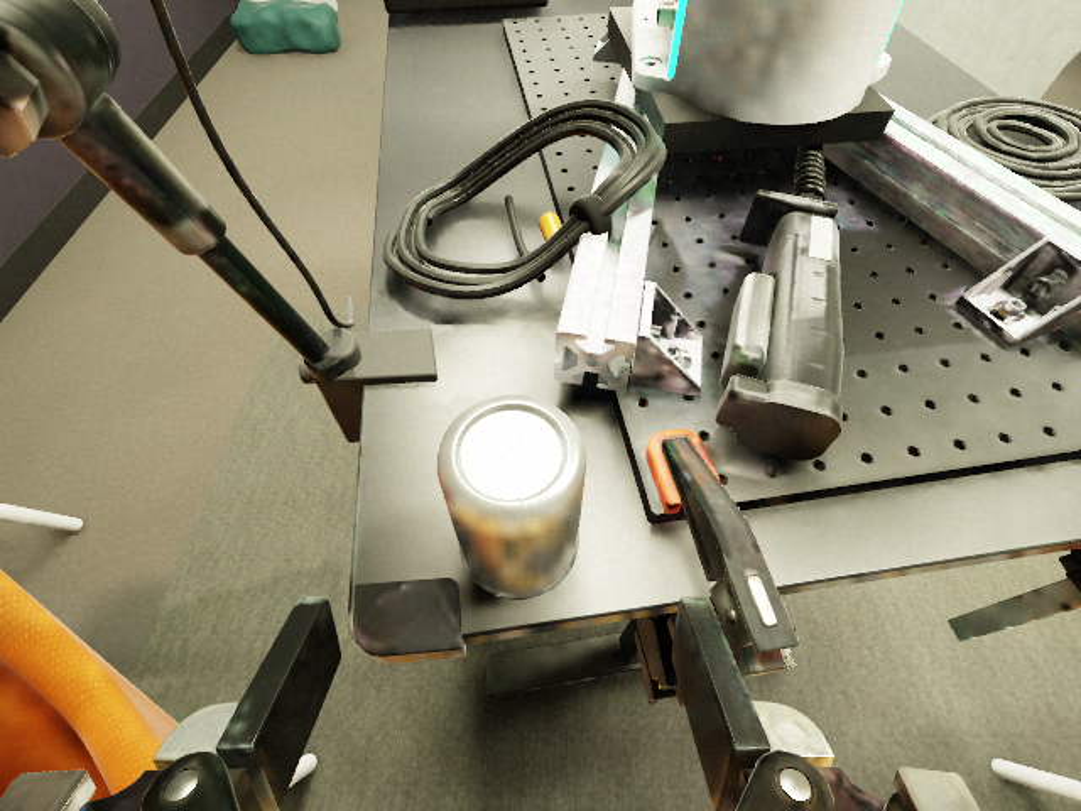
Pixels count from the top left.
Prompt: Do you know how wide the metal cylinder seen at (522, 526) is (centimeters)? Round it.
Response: 5 centimeters.

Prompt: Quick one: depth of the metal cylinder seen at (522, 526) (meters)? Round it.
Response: 0.17 meters.

